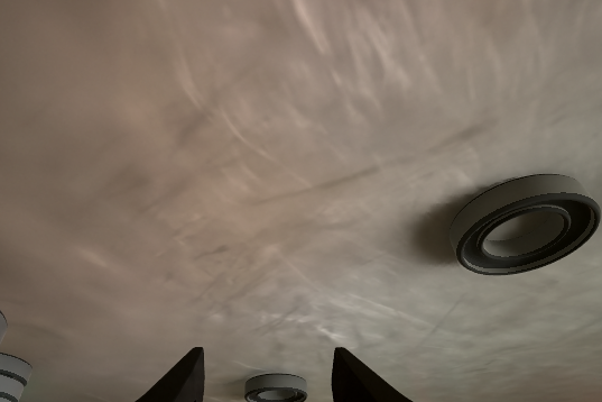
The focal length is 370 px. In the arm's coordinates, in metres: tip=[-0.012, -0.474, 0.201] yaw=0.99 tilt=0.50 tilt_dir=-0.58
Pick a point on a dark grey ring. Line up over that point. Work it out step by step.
Dark grey ring: at (555, 234)
Going straight down, the gripper lands at: (268, 151)
Gap right in the picture ≈ 0.169 m
Gap up in the picture ≈ -0.044 m
Picture right, in the arm's axes = (cos(yaw), sin(yaw)) = (cos(0.99), sin(0.99)) = (0.549, 0.836)
Picture up, in the arm's axes = (-sin(yaw), cos(yaw)) = (-0.836, 0.549)
Move = gap right × picture right + gap up × picture up = 0.169 × (0.549, 0.836) + (-0.044) × (-0.836, 0.549) = (0.130, 0.117) m
Goal = tip + move = (-0.012, -0.474) + (0.130, 0.117) = (0.118, -0.357) m
Distance to move = √(0.130² + 0.117²) = 0.175 m
Lined up before the move (within 0.02 m)? 0.175 ≥ 0.02, so no
